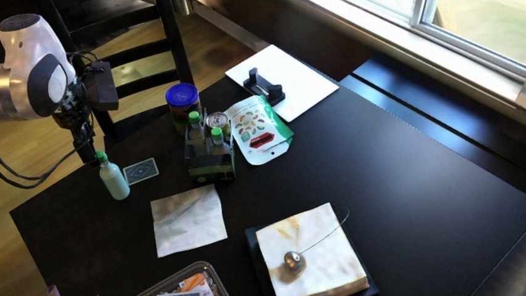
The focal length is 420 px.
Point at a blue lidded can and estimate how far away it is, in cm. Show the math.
Location: (182, 114)
Opposite edges: (171, 115), (200, 106)
Span in the image = sqrt((200 - 171)^2 + (115 - 106)^2) = 30 px
Real span ≈ 8.3 cm
Depth = focal length * real span / span in the image = 420 * 8.3 / 30 = 116.2 cm
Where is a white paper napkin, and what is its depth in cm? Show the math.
Location: (171, 214)
Opposite edges: (154, 229), (221, 211)
Span in the image = sqrt((221 - 154)^2 + (229 - 211)^2) = 69 px
Real span ≈ 16.8 cm
Depth = focal length * real span / span in the image = 420 * 16.8 / 69 = 102.3 cm
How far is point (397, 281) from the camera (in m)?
0.864
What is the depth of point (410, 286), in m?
0.855
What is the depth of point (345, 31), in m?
1.898
